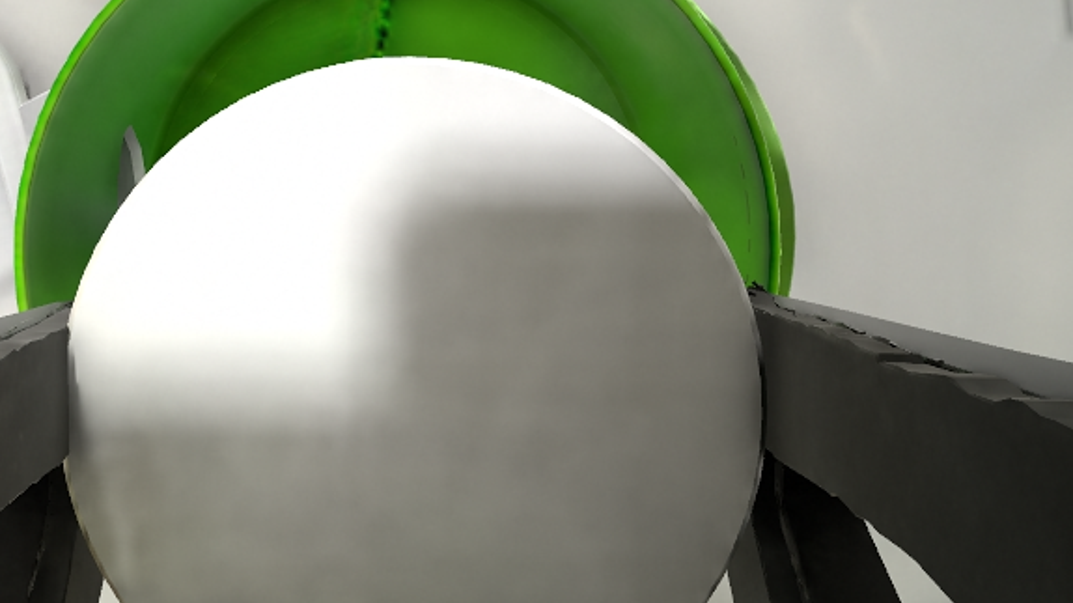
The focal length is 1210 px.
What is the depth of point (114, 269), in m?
0.08
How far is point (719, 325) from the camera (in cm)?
8.2
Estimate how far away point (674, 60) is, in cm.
17.3
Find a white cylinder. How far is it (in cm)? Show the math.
Location: (277, 460)
Edge pixels: (69, 371), (765, 371)
Apparent size = 765 - 69 = 696 px
Physical size ≈ 4.7 cm
Depth = focal length * physical size / apparent size = 1210 * 4.7 / 696 = 8.2 cm
